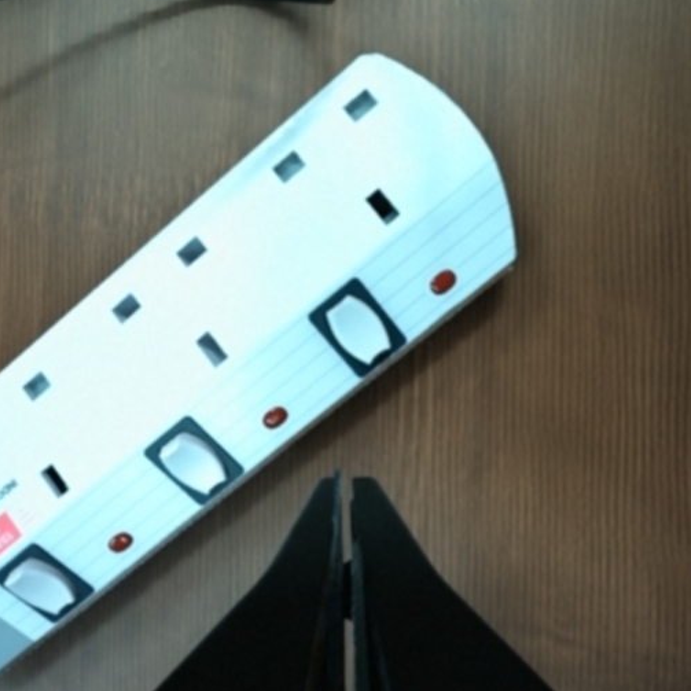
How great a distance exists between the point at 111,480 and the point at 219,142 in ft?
0.33

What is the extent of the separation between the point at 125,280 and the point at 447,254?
81 mm

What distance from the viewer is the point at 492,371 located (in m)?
0.13

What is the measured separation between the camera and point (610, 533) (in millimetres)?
131

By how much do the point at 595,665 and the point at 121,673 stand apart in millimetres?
141

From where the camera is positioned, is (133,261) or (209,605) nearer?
(133,261)

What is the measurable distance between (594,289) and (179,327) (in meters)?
0.11

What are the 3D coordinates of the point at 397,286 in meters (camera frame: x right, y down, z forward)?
(0.013, -0.014, 0.115)

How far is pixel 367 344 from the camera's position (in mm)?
115

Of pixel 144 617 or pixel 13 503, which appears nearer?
pixel 13 503

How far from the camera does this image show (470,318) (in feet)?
0.44

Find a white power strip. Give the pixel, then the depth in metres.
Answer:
[291, 330], 0.116 metres

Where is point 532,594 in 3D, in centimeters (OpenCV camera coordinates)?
(5.3, 7.0, 13.3)

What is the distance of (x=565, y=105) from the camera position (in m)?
0.13

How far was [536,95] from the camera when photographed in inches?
5.24

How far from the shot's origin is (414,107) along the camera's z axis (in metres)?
0.11

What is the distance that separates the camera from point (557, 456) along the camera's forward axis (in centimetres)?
13.2
